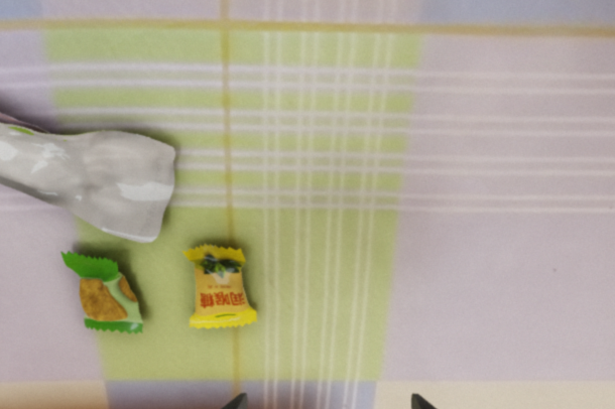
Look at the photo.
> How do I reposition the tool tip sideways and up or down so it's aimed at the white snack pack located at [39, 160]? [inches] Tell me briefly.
4.3 inches left and 3.0 inches up should do it.
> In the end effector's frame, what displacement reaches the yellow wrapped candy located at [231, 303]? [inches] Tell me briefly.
Travel 1.8 inches left, 0.4 inches up and 2.4 inches forward.
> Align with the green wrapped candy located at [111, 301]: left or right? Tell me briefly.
It's left for the green wrapped candy located at [111, 301].
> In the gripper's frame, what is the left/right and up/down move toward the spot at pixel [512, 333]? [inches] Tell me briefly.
It's 3.6 inches right and 0.4 inches down.
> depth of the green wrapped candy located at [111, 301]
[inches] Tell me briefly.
Maybe 8.6 inches.
